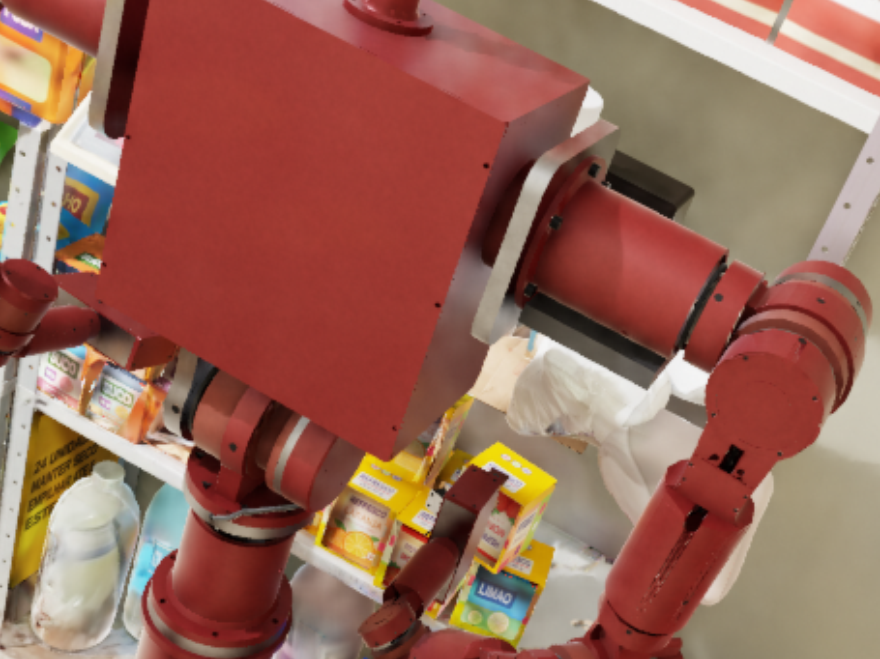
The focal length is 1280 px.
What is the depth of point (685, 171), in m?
1.617
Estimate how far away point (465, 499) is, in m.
1.378
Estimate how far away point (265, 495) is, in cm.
114.9
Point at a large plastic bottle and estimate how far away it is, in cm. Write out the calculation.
Position in the image: (70, 596)
Edges: (42, 553), (127, 574)
Apparent size = √((127 - 42)² + (574 - 553)²) = 88 px
True size ≈ 12.7 cm
Depth = focal length × true size / apparent size = 1280 × 12.7 / 88 = 184.7 cm
